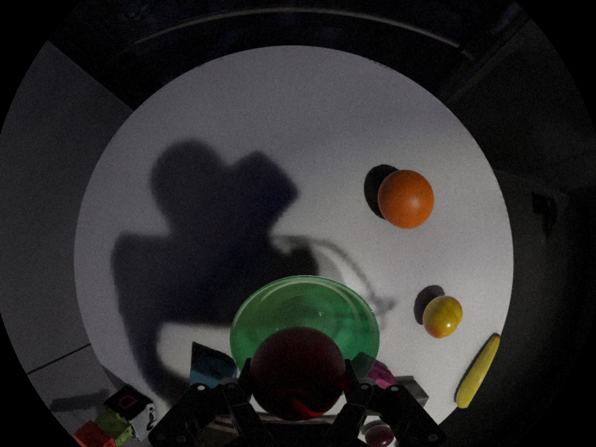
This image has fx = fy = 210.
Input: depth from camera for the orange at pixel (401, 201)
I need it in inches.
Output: Approximately 8 inches
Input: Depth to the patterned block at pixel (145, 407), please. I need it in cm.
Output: Approximately 23 centimetres
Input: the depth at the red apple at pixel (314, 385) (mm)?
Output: Approximately 104 millimetres
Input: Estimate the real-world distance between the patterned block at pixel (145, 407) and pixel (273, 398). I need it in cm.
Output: Approximately 39 centimetres
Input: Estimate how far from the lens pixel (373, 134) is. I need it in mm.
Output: Approximately 281 millimetres
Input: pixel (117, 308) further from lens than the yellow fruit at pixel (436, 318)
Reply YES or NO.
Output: YES
